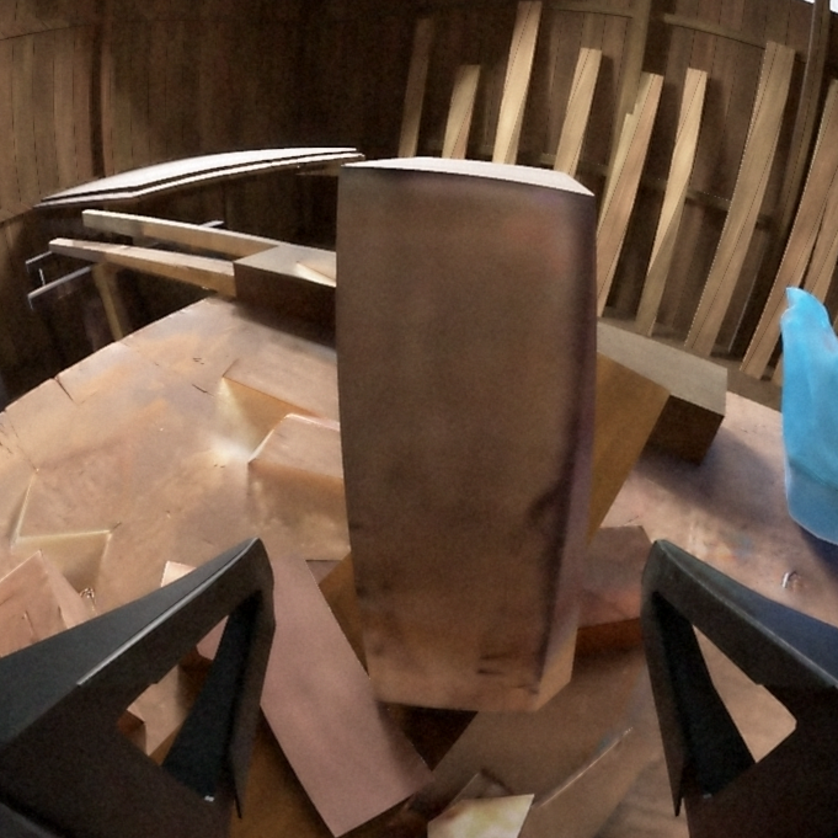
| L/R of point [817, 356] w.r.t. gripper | right |
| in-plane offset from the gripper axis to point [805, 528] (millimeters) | 319 to the right, 165 down |
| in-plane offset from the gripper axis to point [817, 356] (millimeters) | 302 to the right, 12 down |
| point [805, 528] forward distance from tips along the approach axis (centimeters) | 17.1 |
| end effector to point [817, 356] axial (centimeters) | 21.2 |
